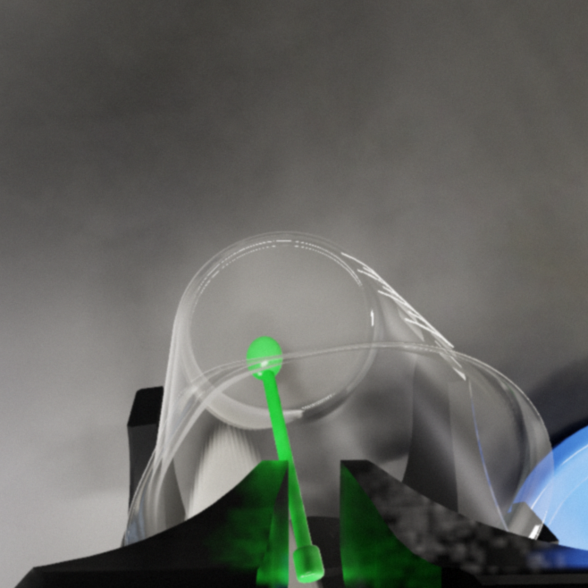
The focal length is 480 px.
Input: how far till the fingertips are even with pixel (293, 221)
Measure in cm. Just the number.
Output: 6.0
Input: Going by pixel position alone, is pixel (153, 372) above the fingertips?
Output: yep
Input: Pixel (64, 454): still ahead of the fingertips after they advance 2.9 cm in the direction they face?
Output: yep
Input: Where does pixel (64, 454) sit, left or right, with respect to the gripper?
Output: left
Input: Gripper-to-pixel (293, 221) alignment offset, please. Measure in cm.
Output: left: 0.6; up: 6.2
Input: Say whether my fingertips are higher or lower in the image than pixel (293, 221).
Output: lower
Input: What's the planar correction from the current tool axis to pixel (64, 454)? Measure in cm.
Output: left: 9.0; down: 2.1
